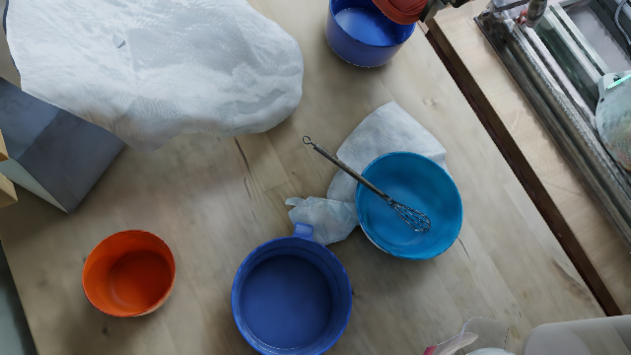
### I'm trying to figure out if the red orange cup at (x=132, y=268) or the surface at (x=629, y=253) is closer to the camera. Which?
The red orange cup at (x=132, y=268)

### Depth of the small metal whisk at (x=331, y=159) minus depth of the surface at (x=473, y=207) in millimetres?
-84 mm

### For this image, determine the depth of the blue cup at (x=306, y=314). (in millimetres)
431 mm

